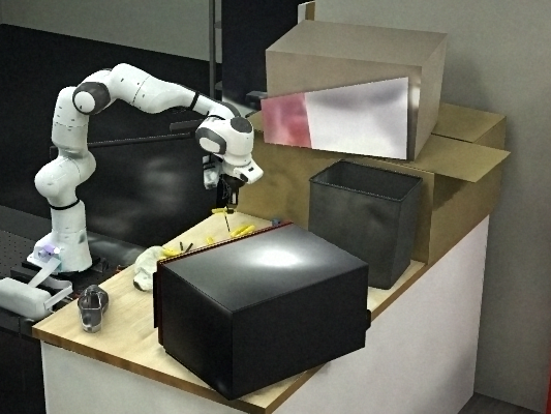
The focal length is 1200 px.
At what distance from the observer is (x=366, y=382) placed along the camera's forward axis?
3.755m

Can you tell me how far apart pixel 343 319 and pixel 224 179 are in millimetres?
683

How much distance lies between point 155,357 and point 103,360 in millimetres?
157

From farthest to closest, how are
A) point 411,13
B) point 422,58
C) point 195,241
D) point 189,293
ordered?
point 411,13 → point 195,241 → point 422,58 → point 189,293

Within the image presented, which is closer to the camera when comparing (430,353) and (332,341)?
(332,341)

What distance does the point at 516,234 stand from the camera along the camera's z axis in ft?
14.719

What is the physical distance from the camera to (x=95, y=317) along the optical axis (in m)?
3.498

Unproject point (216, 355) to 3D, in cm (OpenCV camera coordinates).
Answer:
(-15.5, 39.1, 316.7)

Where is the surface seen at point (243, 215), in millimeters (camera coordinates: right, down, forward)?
(-114, 31, 4287)

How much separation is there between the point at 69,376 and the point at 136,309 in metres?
0.280

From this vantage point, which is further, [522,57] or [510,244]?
[510,244]

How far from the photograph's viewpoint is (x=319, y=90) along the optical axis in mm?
3885

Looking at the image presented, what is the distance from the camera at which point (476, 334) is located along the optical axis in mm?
4629

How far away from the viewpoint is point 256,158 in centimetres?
418.0

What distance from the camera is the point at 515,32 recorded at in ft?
13.829

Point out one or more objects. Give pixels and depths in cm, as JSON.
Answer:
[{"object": "greyish-beige box", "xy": [304, 50], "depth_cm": 389.3}, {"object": "dark grey shoe", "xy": [91, 318], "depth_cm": 349.2}]

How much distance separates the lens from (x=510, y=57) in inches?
167.60

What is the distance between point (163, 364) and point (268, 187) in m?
1.023
